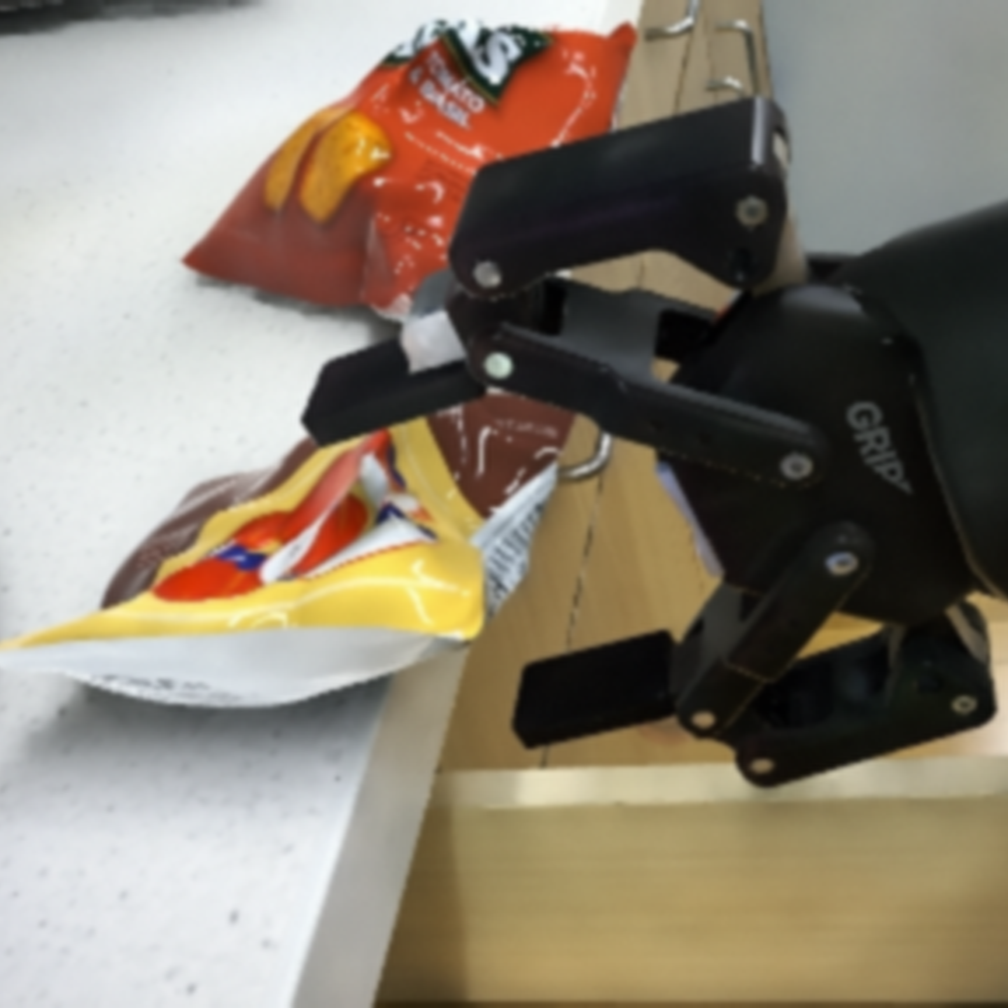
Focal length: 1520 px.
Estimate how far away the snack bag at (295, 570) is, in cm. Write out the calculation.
Real span ≈ 13.1 cm
Edges: (0, 665), (552, 488)
Apparent span = sqrt((552 - 0)^2 + (665 - 488)^2) = 580 px
Distance = focal length * real span / apparent span = 1520 * 13.1 / 580 = 34.3 cm
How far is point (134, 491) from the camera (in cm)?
42.8
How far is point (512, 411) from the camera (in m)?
0.38
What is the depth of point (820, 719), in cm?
34.2
